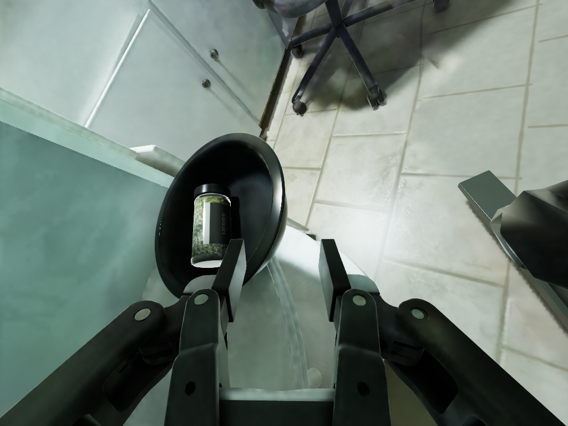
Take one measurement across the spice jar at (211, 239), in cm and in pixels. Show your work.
True size ≈ 8.5 cm
Endpoints: (210, 267), (214, 193)
Apparent size = √((214 − 210)² + (267 − 193)²) = 74 px
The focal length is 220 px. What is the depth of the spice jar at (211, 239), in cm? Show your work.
Depth = focal length × true size ÷ apparent size = 220 × 8.5 ÷ 74 = 25.3 cm
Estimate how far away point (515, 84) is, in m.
0.681
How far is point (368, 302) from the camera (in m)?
0.077
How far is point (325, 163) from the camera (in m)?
0.949
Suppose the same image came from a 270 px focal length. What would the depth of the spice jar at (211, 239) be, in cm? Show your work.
Depth = focal length × true size ÷ apparent size = 270 × 8.5 ÷ 74 = 31.0 cm
